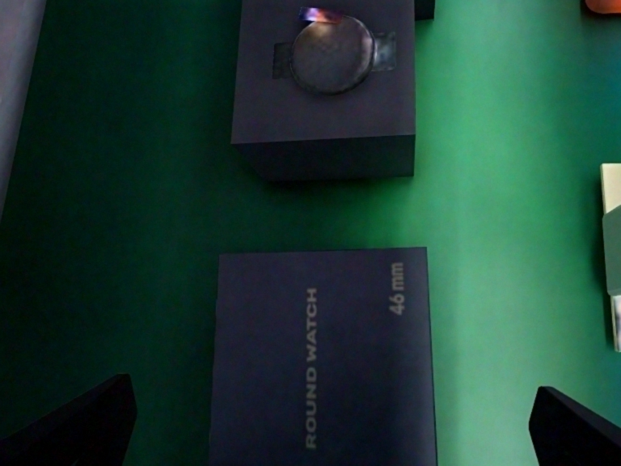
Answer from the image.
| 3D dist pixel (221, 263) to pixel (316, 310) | 5 centimetres |
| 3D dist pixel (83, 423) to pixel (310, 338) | 11 centimetres |
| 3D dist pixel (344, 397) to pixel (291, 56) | 16 centimetres |
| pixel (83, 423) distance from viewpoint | 9 centimetres |
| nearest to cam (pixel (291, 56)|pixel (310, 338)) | pixel (310, 338) |
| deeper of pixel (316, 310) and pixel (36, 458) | pixel (316, 310) |
